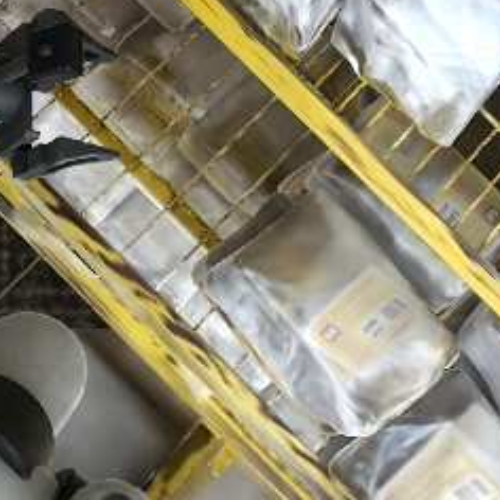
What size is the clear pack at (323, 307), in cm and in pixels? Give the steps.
Actual span ≈ 18.8 cm
Edge pixels: (262, 233), (406, 406)
Span in pixels = √((406 - 262)² + (406 - 233)²) = 225 px
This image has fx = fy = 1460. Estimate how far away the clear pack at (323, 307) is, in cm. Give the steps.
Depth = focal length · actual span / span in pixels = 1460 · 18.8 / 225 = 122.0 cm
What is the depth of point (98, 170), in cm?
149.2
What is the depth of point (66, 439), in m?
2.130
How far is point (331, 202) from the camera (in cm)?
126.2
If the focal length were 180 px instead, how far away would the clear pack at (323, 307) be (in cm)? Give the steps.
Depth = focal length · actual span / span in pixels = 180 · 18.8 / 225 = 15.0 cm
